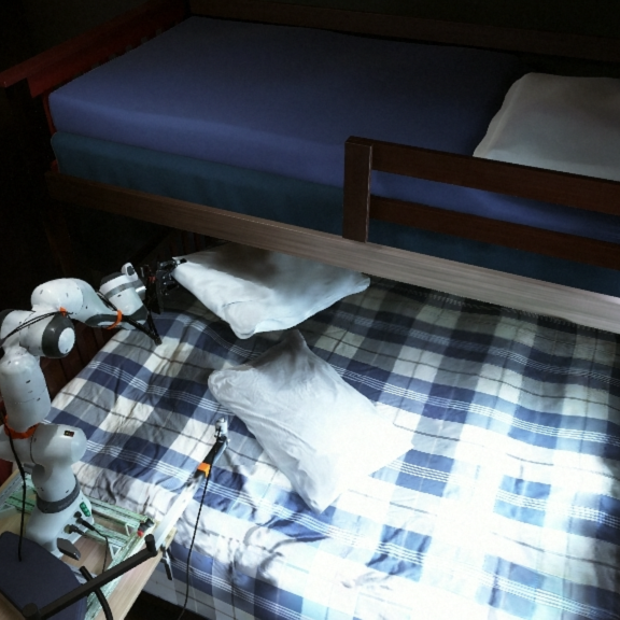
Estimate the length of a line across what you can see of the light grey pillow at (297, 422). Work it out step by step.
Actual size ≈ 36.8 cm
Edges: (264, 451), (345, 382)
Size in pixels = √((345 - 264)² + (451 - 382)²) = 106 px
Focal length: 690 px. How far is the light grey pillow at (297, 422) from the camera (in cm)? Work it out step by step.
Depth = focal length × actual size / size in pixels = 690 × 36.8 / 106 = 239.5 cm
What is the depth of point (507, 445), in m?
2.36
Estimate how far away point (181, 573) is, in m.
2.22
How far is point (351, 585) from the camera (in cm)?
201.0
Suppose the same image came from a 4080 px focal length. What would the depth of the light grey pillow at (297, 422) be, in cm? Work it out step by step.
Depth = focal length × actual size / size in pixels = 4080 × 36.8 / 106 = 1416.5 cm
